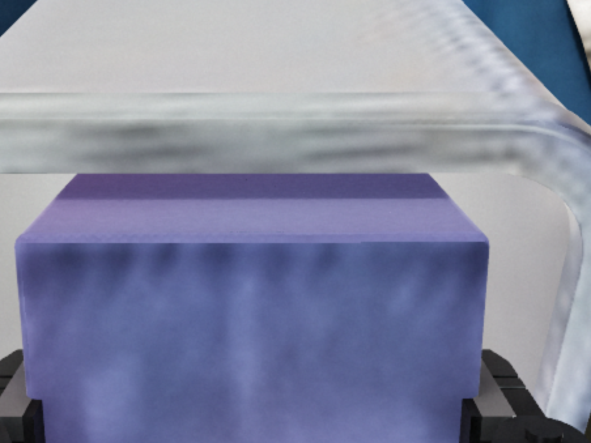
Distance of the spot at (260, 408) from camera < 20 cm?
Yep
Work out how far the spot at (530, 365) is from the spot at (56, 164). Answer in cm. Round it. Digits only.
12
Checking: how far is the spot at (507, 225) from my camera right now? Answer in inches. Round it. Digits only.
8
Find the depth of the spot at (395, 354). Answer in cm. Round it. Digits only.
12
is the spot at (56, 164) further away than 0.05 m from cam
Yep
